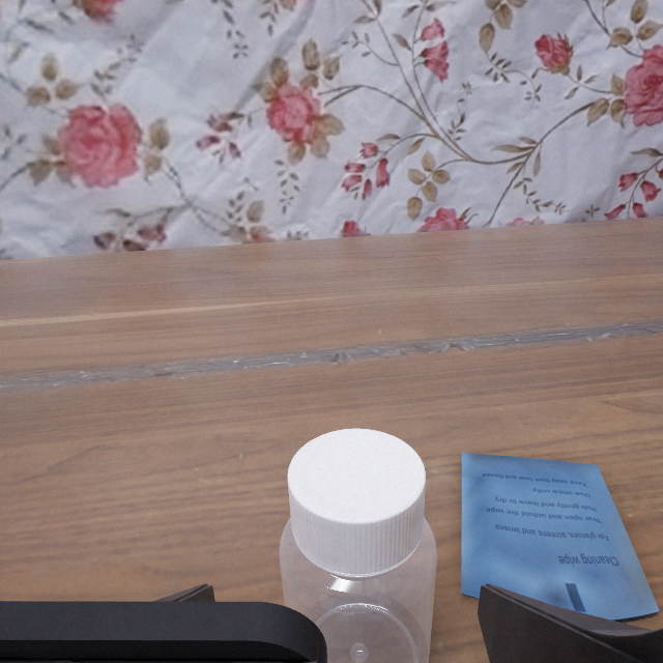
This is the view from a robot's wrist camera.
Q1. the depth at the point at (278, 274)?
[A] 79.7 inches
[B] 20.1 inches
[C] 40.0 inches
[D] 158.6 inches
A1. [B]

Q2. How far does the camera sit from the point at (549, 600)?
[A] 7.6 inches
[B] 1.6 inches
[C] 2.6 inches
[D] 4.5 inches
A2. [A]

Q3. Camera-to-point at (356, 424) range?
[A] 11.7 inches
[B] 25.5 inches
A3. [A]

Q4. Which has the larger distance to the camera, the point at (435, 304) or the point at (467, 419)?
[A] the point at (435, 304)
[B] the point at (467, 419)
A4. [A]

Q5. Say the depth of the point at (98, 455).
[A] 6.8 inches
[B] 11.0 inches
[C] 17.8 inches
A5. [B]

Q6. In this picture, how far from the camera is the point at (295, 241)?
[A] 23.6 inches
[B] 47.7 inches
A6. [A]

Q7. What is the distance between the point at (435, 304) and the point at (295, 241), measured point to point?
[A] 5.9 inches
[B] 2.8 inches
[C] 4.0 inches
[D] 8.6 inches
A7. [D]

